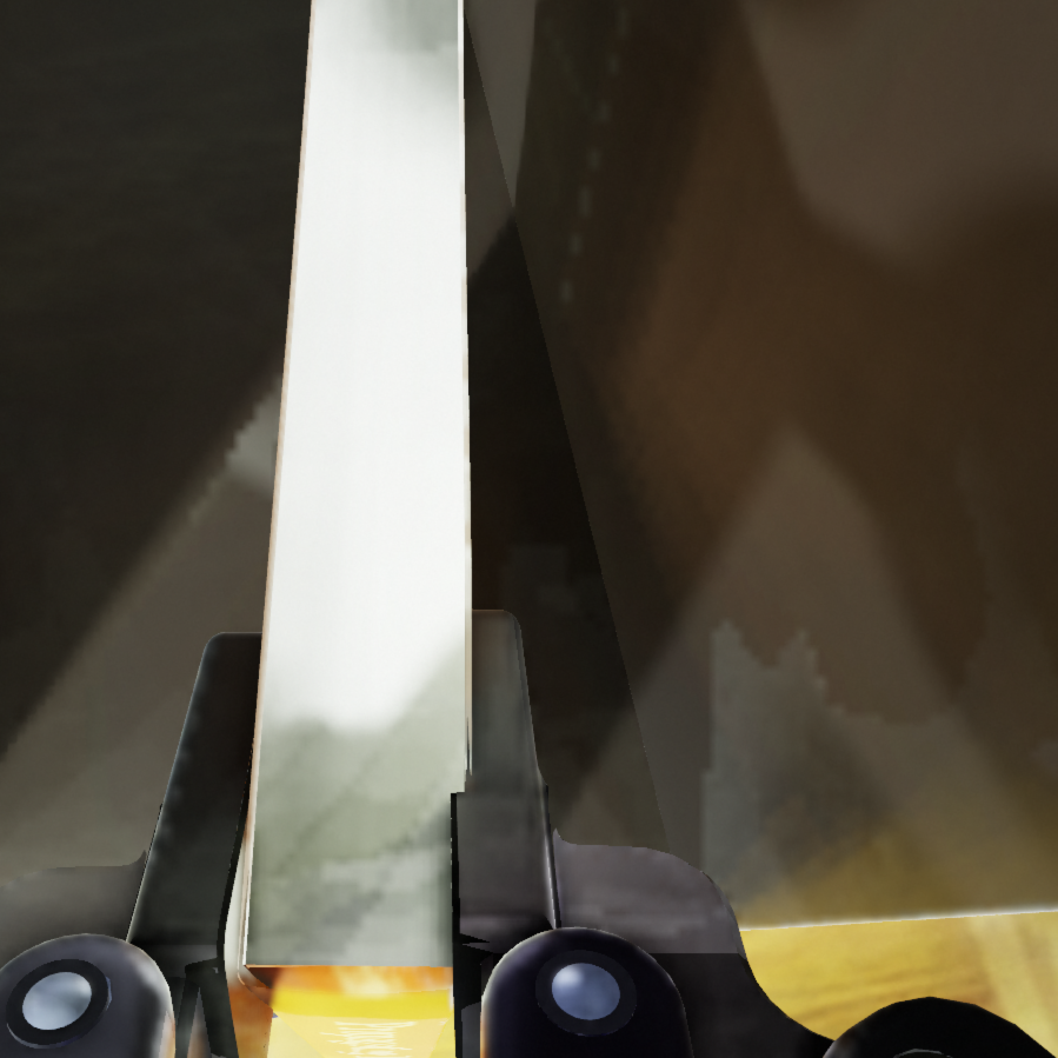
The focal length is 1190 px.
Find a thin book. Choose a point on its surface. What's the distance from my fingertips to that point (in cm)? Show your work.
Where the fingertips would meet: pixel (367, 709), depth ≈ 11.4 cm
Thin book: pixel (339, 920), depth ≈ 8.3 cm
Forward = object depth − fingertip depth = 8.3 − 11.4 = -3.1 cm
Right of the fingertips ≈ 0.0 cm
Down from the fingertips ≈ 0.9 cm
Straight-line distance = √(forward² + right² + down²) = √((-3.1)² + 0.0² + 0.9²) = 3.2 cm
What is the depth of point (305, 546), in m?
0.096
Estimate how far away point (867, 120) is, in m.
0.163
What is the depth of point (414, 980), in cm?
9.0
